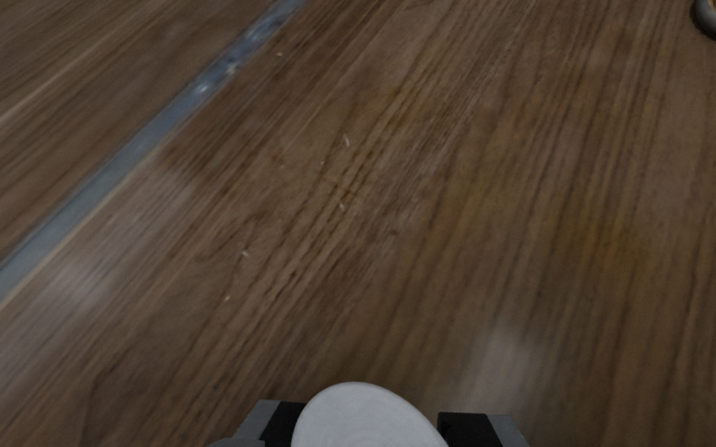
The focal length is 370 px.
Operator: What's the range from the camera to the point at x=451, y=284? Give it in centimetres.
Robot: The point at x=451, y=284 appears at a camera distance of 16.5 cm.
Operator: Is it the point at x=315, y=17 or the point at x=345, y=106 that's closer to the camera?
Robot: Of the point at x=315, y=17 and the point at x=345, y=106, the lower depth value goes to the point at x=345, y=106.
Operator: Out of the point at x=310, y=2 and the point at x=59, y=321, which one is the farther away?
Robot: Between the point at x=310, y=2 and the point at x=59, y=321, the more distant from the lens is the point at x=310, y=2.
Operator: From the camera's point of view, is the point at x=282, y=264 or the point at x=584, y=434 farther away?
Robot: Out of the point at x=584, y=434 and the point at x=282, y=264, the one further from the camera is the point at x=282, y=264.
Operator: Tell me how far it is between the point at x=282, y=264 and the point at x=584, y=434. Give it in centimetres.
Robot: A string stretched from the point at x=282, y=264 to the point at x=584, y=434 would measure 13.9 cm.
